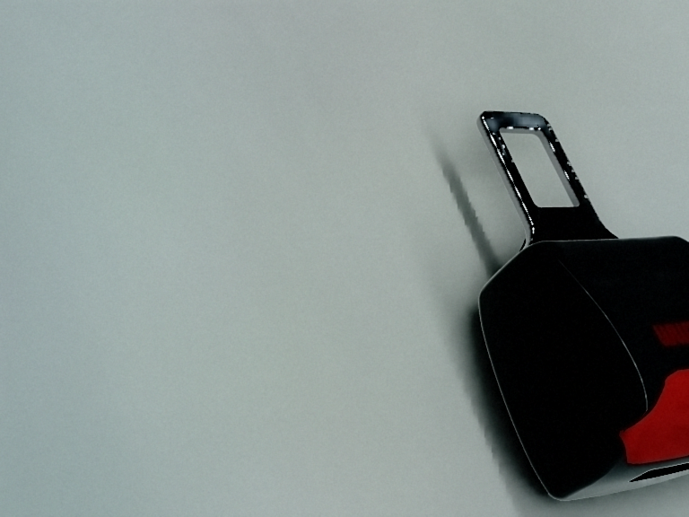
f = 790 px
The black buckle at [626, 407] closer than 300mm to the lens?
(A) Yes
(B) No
(A) Yes
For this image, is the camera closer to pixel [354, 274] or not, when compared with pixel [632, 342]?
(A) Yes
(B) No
(B) No
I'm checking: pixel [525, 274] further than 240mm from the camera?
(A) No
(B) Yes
(A) No
